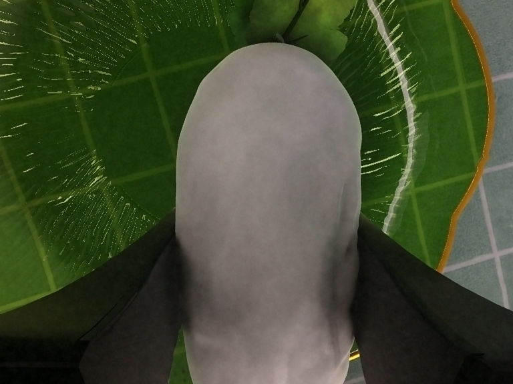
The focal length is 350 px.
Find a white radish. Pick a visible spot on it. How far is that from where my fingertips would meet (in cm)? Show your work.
Where the fingertips would meet: at (267, 229), depth: about 12.1 cm
White radish: at (288, 223), depth: about 8.4 cm
Ahead = object depth - fingertip depth = 8.4 - 12.1 = -3.7 cm
Right of the fingertips: about 0.4 cm
Down from the fingertips: about -0.5 cm
Distance = sqrt(ahead^2 + right^2 + down^2) = sqrt((-3.7)^2 + 0.4^2 + (-0.5)^2) = 3.8 cm
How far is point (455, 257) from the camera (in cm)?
19.6
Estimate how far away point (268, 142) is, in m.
0.083
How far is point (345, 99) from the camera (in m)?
0.094
